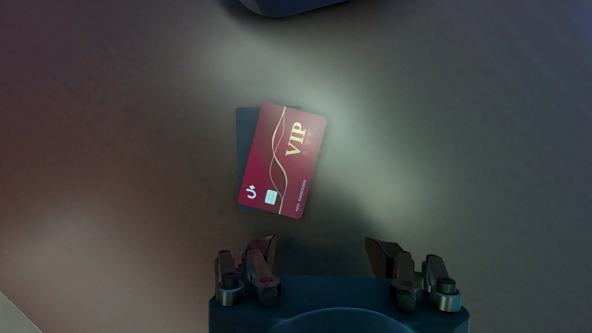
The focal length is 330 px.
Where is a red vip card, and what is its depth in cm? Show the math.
Position in the image: (289, 141)
Opposite edges: (268, 211), (295, 109)
Size in pixels = √((295 - 268)² + (211 - 109)²) = 106 px
Real size ≈ 8.6 cm
Distance = focal length × real size / size in pixels = 330 × 8.6 / 106 = 26.8 cm
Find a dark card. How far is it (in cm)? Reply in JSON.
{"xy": [246, 136], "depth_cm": 26.6}
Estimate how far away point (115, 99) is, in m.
0.27
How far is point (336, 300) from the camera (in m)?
0.12
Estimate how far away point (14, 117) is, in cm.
27.3
